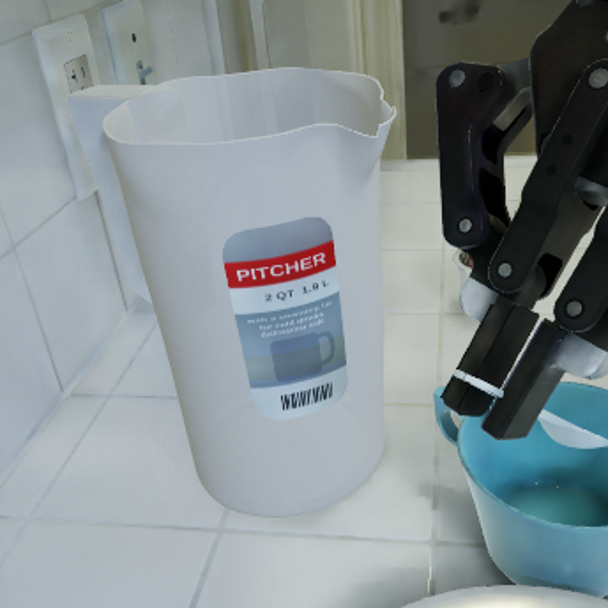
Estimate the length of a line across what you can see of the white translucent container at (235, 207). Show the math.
Real size ≈ 23.7 cm
Edge pixels: (227, 74), (270, 517)
Apparent size = sqrt((270 - 227)^2 + (517 - 74)^2) = 445 px
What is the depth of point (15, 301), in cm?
44.7
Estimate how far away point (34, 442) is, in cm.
46.2
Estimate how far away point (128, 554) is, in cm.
37.6
